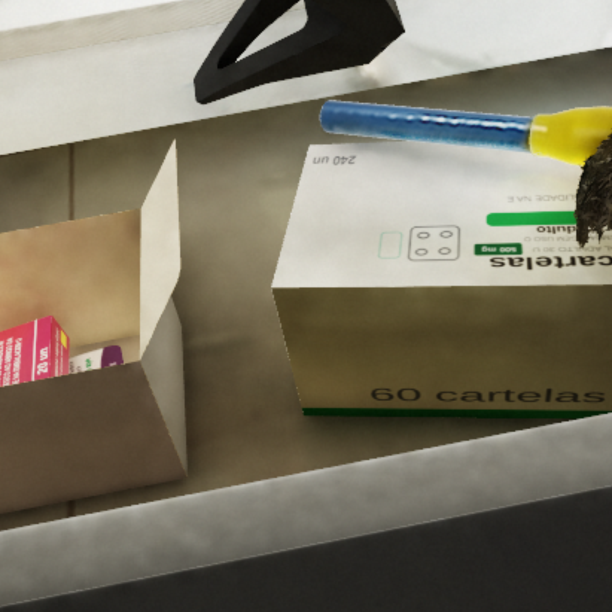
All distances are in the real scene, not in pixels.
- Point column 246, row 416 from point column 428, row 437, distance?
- Somewhere around 0.095 m.
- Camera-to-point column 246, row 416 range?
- Roughly 0.435 m from the viewpoint.
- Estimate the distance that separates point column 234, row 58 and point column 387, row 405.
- ~0.185 m
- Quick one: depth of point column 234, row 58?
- Looks like 0.322 m.
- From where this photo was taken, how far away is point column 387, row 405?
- 0.415 m or so.
